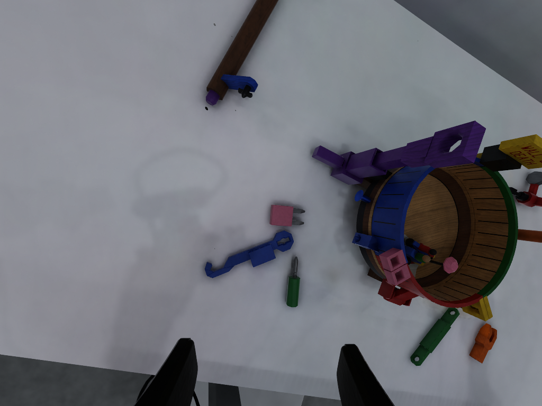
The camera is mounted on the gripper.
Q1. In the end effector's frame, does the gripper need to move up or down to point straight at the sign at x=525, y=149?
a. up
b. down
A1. a

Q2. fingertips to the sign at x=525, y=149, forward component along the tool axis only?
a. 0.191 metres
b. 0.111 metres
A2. a

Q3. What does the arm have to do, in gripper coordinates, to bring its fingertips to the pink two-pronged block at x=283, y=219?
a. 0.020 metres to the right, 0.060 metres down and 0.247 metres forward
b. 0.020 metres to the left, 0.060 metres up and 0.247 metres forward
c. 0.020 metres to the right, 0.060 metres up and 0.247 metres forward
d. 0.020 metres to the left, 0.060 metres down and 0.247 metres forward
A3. a

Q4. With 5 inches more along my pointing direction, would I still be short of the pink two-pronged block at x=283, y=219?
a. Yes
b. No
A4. a

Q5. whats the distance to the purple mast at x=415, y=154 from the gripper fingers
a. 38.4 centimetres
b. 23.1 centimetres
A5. b

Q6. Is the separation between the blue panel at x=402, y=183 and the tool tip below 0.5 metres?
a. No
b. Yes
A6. b

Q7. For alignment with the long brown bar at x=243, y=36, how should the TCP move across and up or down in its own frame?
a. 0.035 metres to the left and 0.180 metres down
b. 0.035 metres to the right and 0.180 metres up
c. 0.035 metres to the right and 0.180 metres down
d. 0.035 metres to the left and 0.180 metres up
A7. d

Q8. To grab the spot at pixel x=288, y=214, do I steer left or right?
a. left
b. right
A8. b

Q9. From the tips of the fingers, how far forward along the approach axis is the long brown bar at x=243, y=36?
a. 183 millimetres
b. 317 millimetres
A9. b

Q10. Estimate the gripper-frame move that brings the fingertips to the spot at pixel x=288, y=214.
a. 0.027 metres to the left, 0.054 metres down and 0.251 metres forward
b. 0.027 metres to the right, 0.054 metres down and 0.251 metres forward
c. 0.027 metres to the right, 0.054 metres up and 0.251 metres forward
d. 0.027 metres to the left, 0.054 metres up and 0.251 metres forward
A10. b

